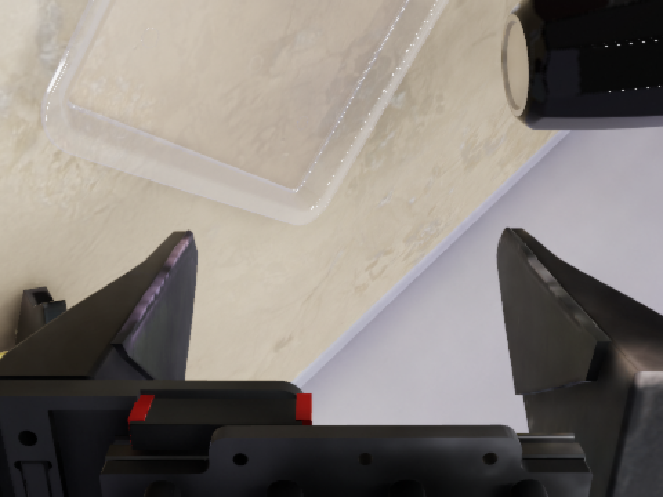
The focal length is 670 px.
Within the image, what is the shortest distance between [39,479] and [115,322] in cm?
3.3

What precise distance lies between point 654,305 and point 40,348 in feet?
2.229

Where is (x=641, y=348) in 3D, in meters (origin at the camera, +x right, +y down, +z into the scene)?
(0.060, 0.019, 0.130)

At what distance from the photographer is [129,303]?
0.148 meters

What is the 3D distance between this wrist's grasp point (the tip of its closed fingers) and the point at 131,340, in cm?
7.9

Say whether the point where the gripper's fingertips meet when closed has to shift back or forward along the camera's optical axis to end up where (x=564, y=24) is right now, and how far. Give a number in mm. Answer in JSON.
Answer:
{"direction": "forward", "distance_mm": 127}

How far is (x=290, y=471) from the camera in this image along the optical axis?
108 mm

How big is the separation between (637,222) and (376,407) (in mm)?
364

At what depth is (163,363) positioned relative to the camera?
16.2 centimetres

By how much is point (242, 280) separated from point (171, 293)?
13.53 inches

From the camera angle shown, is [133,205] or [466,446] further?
[133,205]

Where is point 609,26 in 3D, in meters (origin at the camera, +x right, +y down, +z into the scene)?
(0.134, -0.107, 0.323)

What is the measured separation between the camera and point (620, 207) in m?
0.767

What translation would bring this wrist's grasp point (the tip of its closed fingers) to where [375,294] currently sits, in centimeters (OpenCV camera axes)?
(4.1, 4.0, 49.2)

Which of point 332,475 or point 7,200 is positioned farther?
point 7,200

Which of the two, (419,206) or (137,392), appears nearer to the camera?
(137,392)

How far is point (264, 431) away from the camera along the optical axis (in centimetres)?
10.7

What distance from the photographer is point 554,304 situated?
0.154 meters

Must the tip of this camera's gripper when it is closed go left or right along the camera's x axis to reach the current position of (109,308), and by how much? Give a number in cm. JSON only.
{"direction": "left", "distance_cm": 5.3}

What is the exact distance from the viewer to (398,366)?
2.225 ft

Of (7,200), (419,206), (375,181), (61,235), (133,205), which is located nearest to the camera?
(7,200)

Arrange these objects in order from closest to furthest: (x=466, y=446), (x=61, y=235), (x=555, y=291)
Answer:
(x=466, y=446)
(x=555, y=291)
(x=61, y=235)

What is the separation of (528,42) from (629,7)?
4.8cm

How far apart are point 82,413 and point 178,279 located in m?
0.059

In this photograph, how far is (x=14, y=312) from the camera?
36.9 centimetres

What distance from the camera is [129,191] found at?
38.3cm

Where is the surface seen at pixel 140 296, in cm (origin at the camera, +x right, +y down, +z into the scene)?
(-4.3, 1.1, 15.1)
